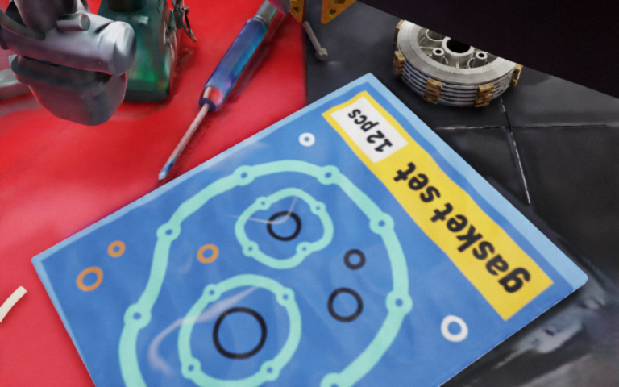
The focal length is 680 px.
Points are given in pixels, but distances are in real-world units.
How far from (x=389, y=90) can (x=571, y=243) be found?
0.673 ft

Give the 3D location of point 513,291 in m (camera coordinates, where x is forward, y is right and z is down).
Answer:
(0.472, 0.142, 0.068)

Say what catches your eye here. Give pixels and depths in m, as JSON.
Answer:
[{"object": "long silver bolt", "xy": [321, 52], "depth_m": 0.624}, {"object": "blue handled screwdriver", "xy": [261, 21], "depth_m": 0.635}, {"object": "grey metallic component", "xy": [73, 74], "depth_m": 0.407}, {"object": "white strip", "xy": [11, 297], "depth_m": 0.474}, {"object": "blue gasket pack", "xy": [263, 299], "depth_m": 0.473}]

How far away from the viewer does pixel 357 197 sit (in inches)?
20.82

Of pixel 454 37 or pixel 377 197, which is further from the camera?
pixel 377 197

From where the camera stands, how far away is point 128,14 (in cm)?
58.4

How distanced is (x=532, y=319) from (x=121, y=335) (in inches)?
11.01

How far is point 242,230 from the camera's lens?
508 millimetres

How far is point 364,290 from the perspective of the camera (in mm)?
474

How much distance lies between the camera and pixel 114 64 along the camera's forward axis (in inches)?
15.33

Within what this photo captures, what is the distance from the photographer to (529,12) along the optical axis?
30.5 centimetres

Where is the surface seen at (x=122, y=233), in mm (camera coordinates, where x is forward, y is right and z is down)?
(508, -141, 30)

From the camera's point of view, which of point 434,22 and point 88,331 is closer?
point 434,22

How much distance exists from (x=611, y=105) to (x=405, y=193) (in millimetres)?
219

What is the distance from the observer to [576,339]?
0.461 metres

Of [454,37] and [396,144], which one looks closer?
[454,37]

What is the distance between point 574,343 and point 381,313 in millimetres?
132

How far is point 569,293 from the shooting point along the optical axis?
47.5cm
